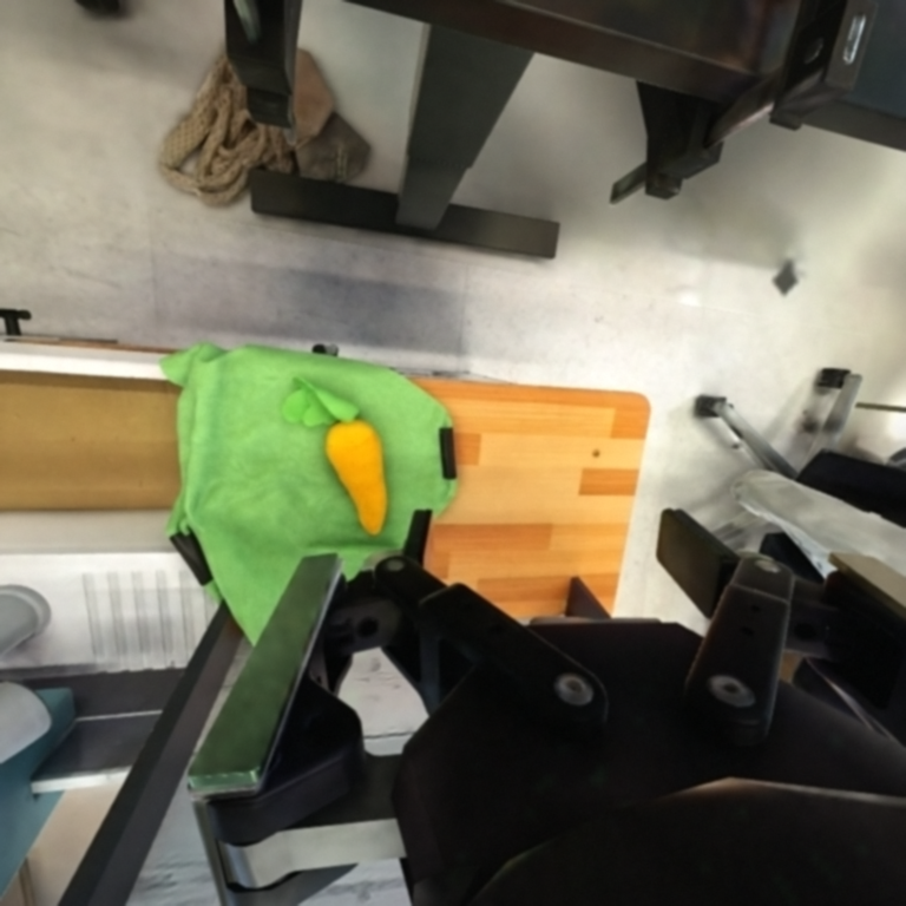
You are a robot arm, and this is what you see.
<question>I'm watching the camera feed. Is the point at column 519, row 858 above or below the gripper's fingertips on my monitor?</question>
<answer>below</answer>
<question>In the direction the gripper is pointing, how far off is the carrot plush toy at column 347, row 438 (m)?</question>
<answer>0.15 metres</answer>
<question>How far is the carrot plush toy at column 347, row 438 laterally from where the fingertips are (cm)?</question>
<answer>left: 12 centimetres</answer>
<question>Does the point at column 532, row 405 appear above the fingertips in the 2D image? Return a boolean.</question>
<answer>true</answer>
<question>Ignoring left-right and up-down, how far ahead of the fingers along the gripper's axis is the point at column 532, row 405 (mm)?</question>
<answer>224 millimetres</answer>
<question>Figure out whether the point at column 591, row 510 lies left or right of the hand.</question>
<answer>right</answer>
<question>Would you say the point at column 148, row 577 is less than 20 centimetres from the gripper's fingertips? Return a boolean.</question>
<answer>false</answer>
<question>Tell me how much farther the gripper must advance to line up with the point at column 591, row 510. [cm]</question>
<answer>23 centimetres</answer>
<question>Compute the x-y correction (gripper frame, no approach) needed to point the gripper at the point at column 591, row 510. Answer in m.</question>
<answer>right: 0.10 metres and down: 0.11 metres</answer>
